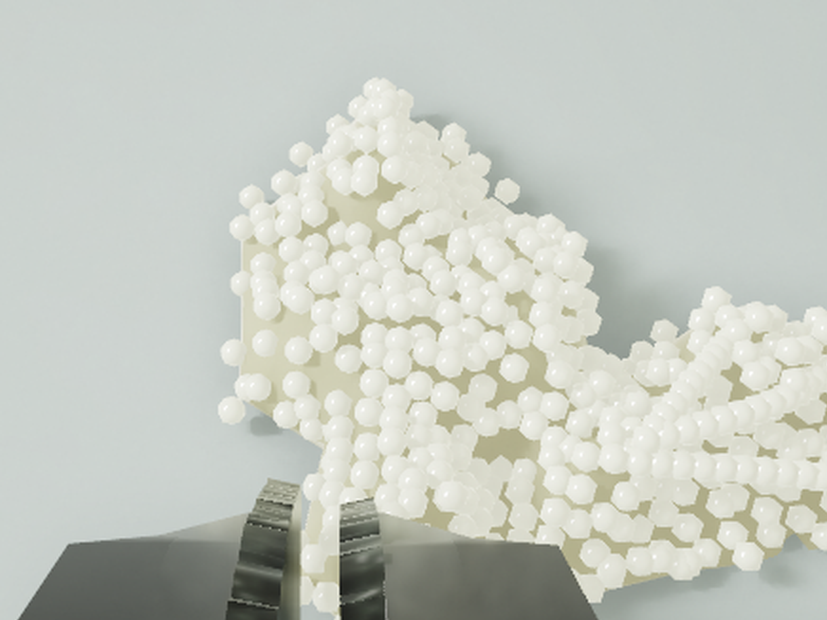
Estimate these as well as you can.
(1) Say whether the spot at (439, 423) is left of the gripper. Return a boolean.
Solution: false
(2) Self-check: in my camera frame, up or down to aim at the spot at (661, 353)?
Solution: up
(3) Does the spot at (661, 353) appear on the left or right relative to the tool tip?
Solution: right
(4) how far till the fingertips are even with the spot at (439, 423)
Give it in m.
Solution: 0.008 metres
(5) Should the arm shift up or down, in the image from its camera, to be aimed at the spot at (279, 327)?
Solution: up
(6) If I wanted my jaws lined up with the spot at (279, 327), how far would I slide sideways, in m?
Solution: 0.004 metres to the left
(7) How far ahead of the fingertips, along the approach axis, is the spot at (279, 327), in m?
Solution: 0.014 metres
